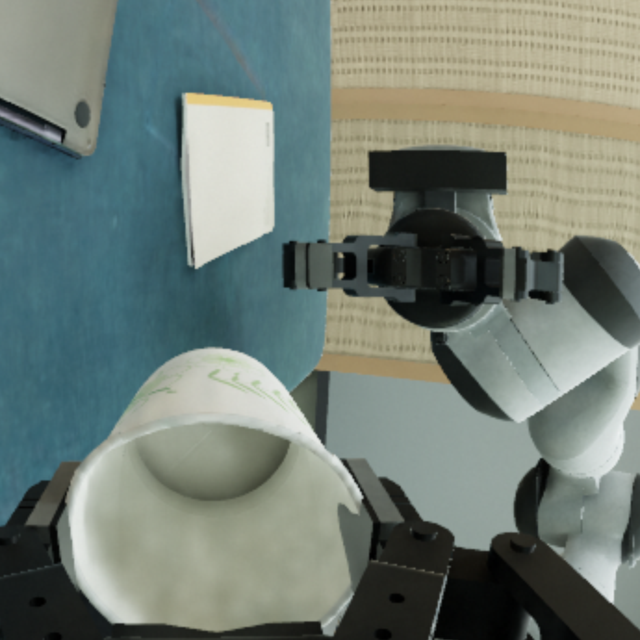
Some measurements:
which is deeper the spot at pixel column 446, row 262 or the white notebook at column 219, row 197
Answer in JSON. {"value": "white notebook at column 219, row 197"}
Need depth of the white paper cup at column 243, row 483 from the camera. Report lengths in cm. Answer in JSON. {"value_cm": 20.3}
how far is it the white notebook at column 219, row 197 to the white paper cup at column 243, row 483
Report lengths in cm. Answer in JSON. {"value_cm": 38.9}
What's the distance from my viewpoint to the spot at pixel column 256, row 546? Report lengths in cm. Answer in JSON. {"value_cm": 17.2}
